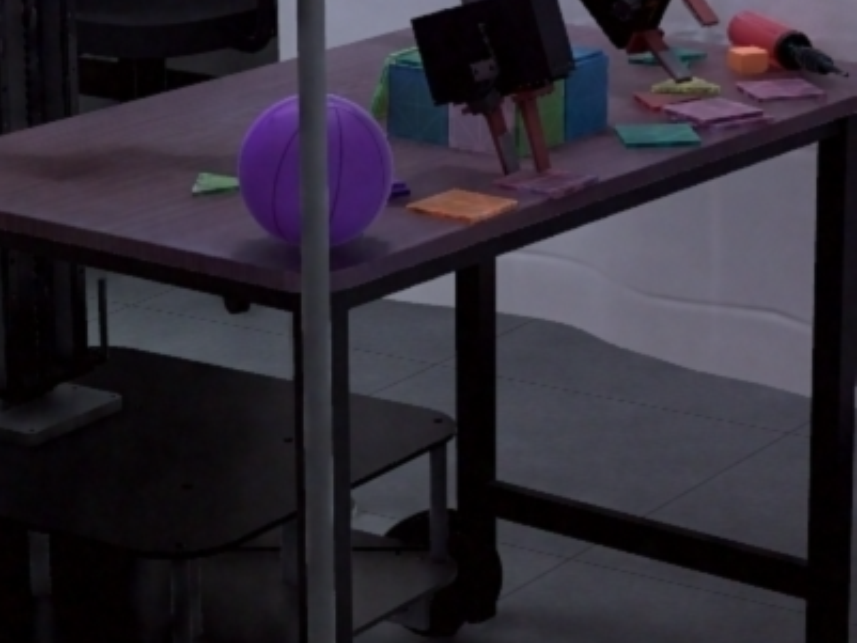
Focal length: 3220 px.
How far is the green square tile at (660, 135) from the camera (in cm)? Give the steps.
Real size ≈ 7.7 cm
Edges: (617, 137), (696, 134)
Size in the image = √((696 - 617)² + (137 - 134)²) = 79 px
Depth = focal length × real size / size in the image = 3220 × 7.7 / 79 = 313.8 cm
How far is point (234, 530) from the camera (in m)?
3.38
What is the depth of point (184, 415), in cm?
375.5
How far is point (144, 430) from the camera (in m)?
3.71
